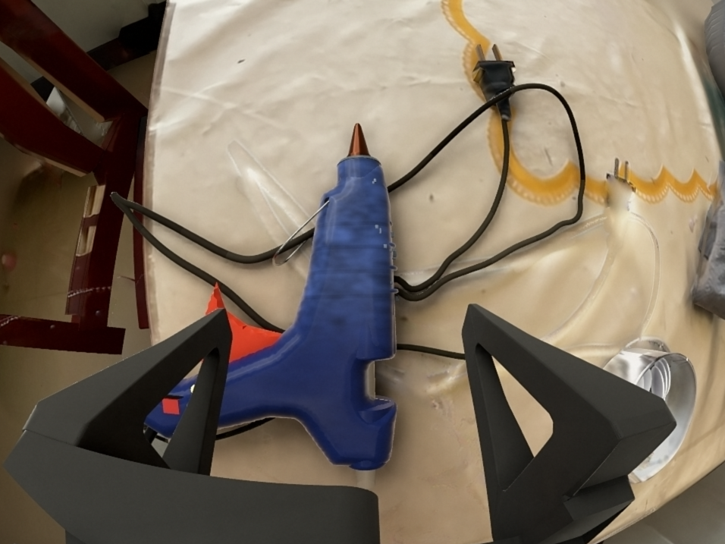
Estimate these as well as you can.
left or right for the black power cord @ 396,278
Reply in plain English.
The black power cord @ 396,278 is positioned to the gripper's right.
how far is the black power cord @ 396,278 in front of gripper along the direction its pointing
Reply in plain English.
In the pointing direction, the distance still to close between the jaws and the black power cord @ 396,278 is 0.073 m.
Project the fingertip-to-blue hot glue gun @ 353,274 vector onto the approach axis: how long is it? Reply in plain English.
The fingertips would come level with the blue hot glue gun @ 353,274 after a forward move of 0.049 m.
What distance along the pointing axis separates the jaws from the spot at pixel 304,381? Reply in plain English.
The axial distance from the jaws to the spot at pixel 304,381 is 0.017 m.
How far sideways must you move the gripper to be aligned with the blue hot glue gun @ 353,274? Reply in plain English.
The TCP must translate sideways to align with the blue hot glue gun @ 353,274, by 0.004 m to the right.
what depth is the spot at pixel 241,381 at
Reply in plain English.
Along the camera's viewing axis, the spot at pixel 241,381 is 0.167 m out.
How far left or right of the fingertips is the spot at pixel 304,381? Reply in plain English.
The side-to-side move that centers the gripper on the spot at pixel 304,381 is 0.021 m to the left.
How far is the spot at pixel 710,231 from the end of the gripper fingers? Reply in plain English.
Measured at the fingertips, my distance to the spot at pixel 710,231 is 0.347 m.
